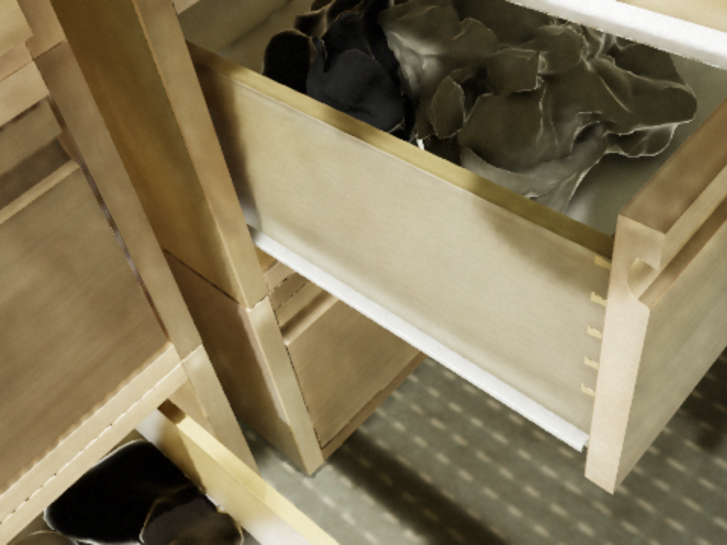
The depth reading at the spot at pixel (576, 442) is 0.442 metres.
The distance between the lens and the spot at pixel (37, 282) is 0.452 metres.
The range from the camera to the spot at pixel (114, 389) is 0.545 metres.
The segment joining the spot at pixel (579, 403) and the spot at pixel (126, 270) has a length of 0.271 metres.
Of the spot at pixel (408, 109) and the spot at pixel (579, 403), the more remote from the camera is the spot at pixel (408, 109).
